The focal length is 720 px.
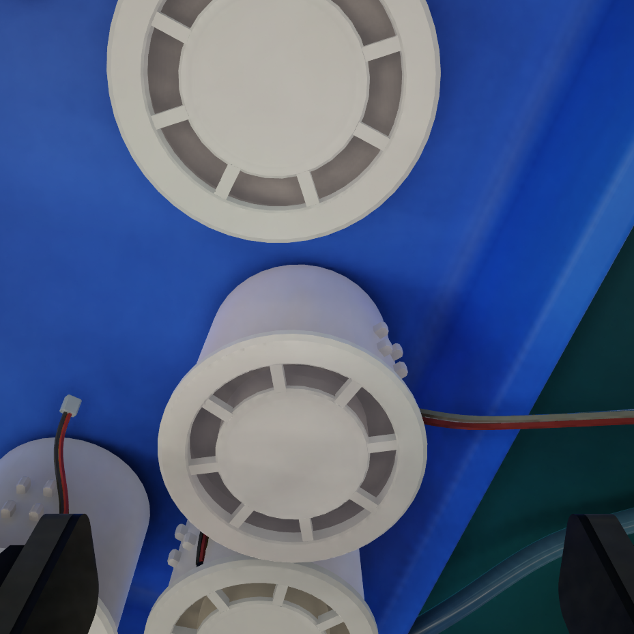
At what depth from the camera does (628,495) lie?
8.91 inches

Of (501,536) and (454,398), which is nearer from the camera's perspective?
(454,398)

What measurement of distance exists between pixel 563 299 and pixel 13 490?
147mm

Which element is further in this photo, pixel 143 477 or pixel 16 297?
pixel 143 477

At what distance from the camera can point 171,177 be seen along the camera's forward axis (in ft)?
0.420

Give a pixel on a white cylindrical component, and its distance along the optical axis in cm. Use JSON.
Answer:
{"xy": [334, 410], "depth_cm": 14.7}

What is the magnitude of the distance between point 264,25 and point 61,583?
0.096 metres

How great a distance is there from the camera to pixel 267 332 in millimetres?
143

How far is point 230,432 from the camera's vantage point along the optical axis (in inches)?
5.89

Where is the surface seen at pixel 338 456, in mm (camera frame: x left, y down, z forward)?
(-5, 29, 152)

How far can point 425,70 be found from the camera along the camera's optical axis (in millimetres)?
121

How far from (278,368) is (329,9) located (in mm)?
67

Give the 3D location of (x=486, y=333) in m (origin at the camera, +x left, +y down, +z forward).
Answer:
(-0.044, 0.004, 0.185)

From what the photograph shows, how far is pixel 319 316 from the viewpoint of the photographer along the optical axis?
0.520 ft

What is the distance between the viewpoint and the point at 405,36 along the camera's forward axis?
11.9 cm

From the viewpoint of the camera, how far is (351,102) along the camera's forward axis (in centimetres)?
12.4

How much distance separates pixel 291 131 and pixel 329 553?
93mm

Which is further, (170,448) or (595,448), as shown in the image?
(595,448)
